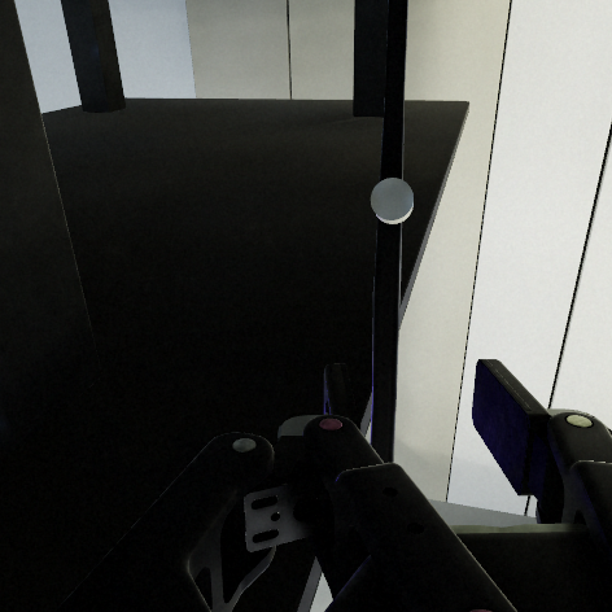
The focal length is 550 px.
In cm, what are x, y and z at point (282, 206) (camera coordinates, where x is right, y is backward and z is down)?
(-2.3, -51.9, -9.4)

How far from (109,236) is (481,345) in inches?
58.27

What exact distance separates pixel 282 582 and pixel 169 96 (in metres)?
1.723

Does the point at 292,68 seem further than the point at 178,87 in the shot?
No

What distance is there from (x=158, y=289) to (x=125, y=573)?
0.297 meters

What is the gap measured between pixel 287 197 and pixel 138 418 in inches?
13.55

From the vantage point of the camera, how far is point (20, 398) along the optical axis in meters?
0.222

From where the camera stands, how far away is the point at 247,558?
0.113m

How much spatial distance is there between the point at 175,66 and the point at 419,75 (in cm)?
72.4

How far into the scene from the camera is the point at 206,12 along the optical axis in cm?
148.1

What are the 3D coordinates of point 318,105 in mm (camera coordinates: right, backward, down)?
(25, -1129, -414)

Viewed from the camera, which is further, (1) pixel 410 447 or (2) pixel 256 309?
(1) pixel 410 447

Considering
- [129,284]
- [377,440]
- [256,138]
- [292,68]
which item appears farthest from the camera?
[292,68]

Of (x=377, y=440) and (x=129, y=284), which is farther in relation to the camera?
(x=129, y=284)

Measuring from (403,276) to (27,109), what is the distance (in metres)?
0.245

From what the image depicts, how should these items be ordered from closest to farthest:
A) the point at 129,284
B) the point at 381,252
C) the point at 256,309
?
the point at 381,252 < the point at 256,309 < the point at 129,284

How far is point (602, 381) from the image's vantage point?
1694mm

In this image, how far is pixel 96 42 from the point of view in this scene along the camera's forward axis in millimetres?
1061

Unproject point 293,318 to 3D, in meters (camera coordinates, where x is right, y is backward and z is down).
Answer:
(-0.007, -0.323, 0.007)

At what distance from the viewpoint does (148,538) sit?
0.281ft

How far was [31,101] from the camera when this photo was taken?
0.208 metres

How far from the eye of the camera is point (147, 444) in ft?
0.752

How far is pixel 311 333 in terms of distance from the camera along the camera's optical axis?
307mm
